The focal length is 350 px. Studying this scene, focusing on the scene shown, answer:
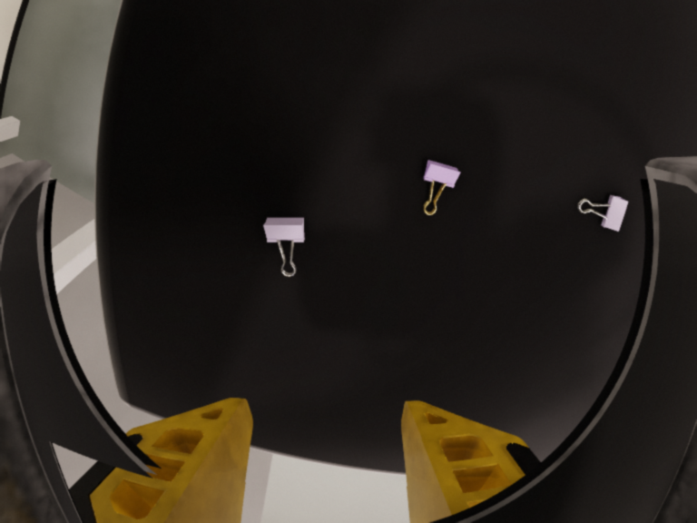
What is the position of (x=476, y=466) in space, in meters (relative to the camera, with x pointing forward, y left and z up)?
(0.064, -0.028, -0.045)

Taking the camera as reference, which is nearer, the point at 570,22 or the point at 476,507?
the point at 476,507

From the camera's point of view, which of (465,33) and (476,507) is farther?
(465,33)

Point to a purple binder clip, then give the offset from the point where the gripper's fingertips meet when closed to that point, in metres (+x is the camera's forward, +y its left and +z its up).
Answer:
[276,232], offset (0.073, 0.029, 0.061)

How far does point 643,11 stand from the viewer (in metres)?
0.110

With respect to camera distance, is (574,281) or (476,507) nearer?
(476,507)

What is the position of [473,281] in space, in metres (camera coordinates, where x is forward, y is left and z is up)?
(0.193, -0.072, -0.012)

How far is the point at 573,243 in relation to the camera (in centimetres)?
18.0

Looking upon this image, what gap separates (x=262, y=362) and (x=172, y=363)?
0.074m

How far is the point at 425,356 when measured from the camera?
0.221m

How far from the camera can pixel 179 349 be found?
22.4cm

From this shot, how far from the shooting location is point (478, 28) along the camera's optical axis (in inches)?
5.10

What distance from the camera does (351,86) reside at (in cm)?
14.6

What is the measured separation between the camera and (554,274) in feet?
0.625

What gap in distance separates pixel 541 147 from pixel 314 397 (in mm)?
220

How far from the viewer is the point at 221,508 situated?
0.233 ft

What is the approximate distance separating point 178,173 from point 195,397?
0.181 m
